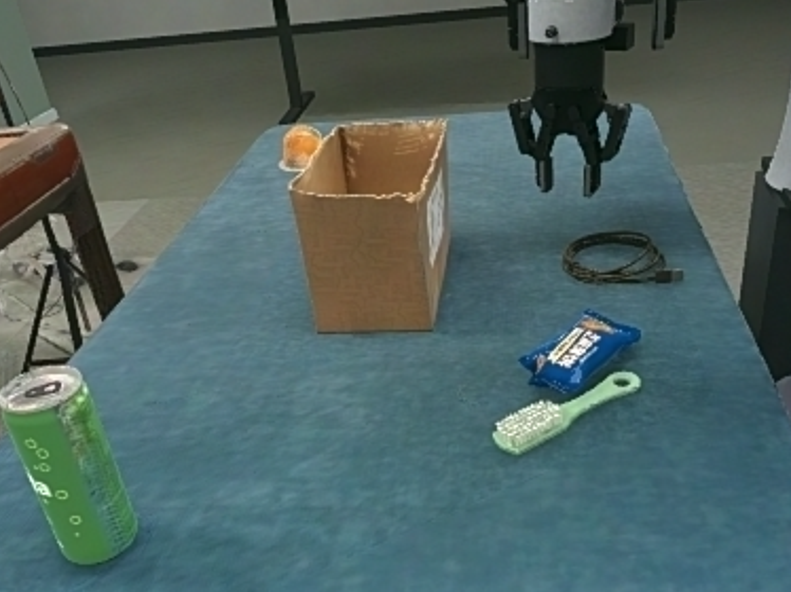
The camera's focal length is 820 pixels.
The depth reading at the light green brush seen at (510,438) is 673 mm.
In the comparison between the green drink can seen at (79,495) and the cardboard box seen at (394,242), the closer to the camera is the green drink can.
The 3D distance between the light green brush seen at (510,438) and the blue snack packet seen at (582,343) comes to 133 mm.
